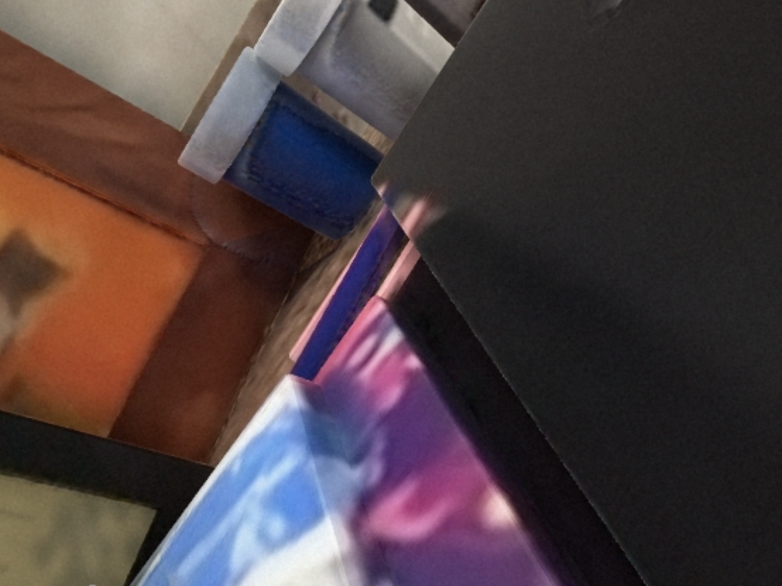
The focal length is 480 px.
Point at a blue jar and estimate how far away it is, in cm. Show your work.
Location: (316, 185)
Edge pixels: (211, 104), (374, 200)
Span in pixels = √((374 − 211)² + (200 − 104)²) = 189 px
True span ≈ 6.1 cm
Depth = focal length × true span ÷ span in pixels = 480 × 6.1 ÷ 189 = 15.5 cm
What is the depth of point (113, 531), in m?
0.151
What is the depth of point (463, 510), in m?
0.061
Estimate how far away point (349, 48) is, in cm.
14.8
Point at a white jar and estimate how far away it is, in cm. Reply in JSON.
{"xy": [329, 17], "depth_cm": 14.0}
